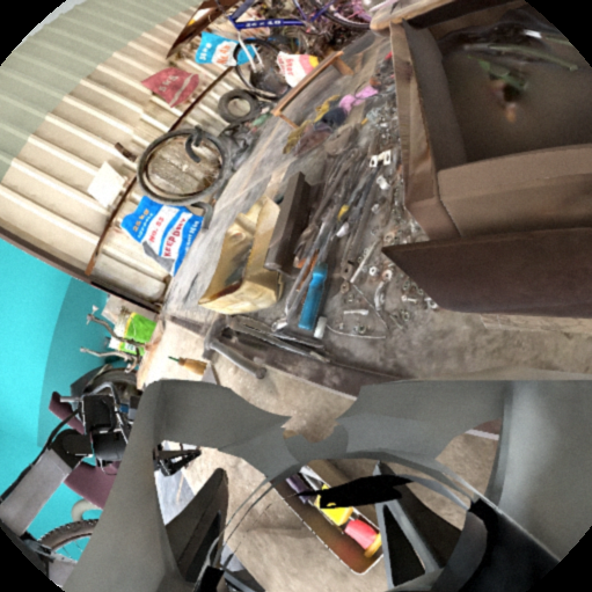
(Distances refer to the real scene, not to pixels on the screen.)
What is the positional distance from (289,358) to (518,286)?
1.212ft

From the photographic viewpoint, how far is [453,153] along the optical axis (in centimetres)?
11.8

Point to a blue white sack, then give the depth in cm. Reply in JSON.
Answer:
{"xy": [165, 239], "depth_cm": 129.7}

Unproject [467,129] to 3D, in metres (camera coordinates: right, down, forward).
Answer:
(0.146, -0.142, 0.153)

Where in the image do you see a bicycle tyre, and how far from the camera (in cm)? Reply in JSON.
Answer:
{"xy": [196, 197], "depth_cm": 142.1}

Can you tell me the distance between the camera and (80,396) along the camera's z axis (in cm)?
95.1

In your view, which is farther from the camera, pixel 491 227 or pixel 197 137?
pixel 197 137

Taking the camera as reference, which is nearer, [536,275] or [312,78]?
[536,275]

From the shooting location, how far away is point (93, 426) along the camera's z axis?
1.085ft

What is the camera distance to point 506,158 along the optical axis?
64mm

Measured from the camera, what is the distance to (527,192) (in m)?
0.061

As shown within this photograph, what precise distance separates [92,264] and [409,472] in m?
1.703

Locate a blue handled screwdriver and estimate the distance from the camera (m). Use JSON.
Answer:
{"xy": [321, 271], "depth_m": 0.420}

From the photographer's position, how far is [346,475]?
0.866ft

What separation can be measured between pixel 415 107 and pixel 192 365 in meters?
0.658

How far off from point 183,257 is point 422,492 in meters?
1.586

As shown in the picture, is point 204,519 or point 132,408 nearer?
point 204,519

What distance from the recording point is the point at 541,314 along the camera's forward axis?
11.4 cm

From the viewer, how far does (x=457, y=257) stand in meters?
0.097

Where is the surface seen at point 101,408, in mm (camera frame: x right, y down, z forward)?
(-361, 208, 351)
